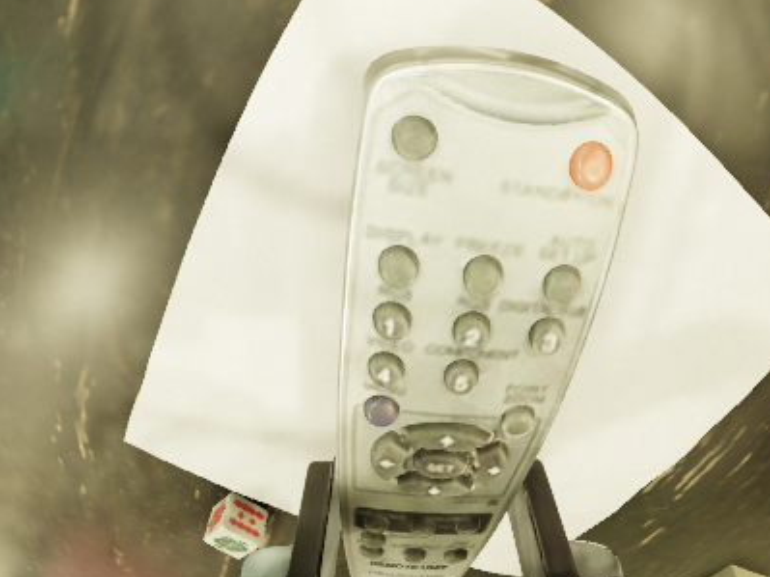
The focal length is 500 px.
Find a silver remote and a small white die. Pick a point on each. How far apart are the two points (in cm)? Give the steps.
Silver remote: pixel (466, 184), depth ~ 7.5 cm
Small white die: pixel (240, 531), depth ~ 15.2 cm
Gap in the image plane ~ 11.3 cm
Depth gap = 15.2 - 7.5 = 7.7 cm
Straight-line distance = sqrt(gap in the image plane**2 + depth gap**2) = sqrt(11.3**2 + 7.7**2) = 13.7 cm
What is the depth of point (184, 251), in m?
0.114
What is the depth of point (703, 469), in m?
0.159
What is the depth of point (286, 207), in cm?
10.5
